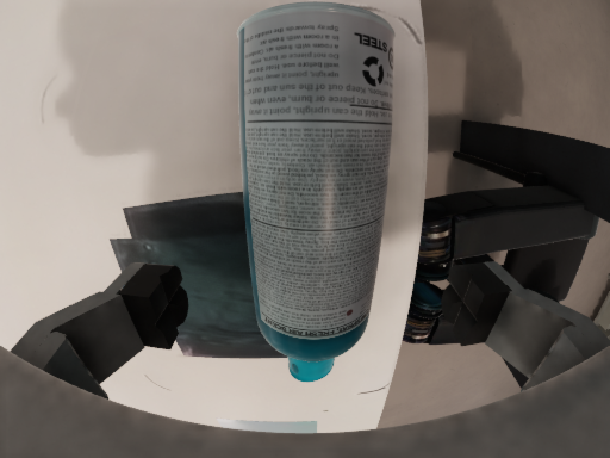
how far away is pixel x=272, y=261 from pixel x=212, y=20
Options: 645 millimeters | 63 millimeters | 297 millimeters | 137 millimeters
137 millimeters
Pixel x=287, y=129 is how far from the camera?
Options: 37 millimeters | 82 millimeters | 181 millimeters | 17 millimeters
82 millimeters
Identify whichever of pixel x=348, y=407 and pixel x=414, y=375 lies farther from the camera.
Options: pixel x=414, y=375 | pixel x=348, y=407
pixel x=414, y=375
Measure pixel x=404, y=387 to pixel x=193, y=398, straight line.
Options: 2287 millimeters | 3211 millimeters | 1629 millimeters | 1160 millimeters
1629 millimeters
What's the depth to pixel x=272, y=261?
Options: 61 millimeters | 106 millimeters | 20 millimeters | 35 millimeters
106 millimeters
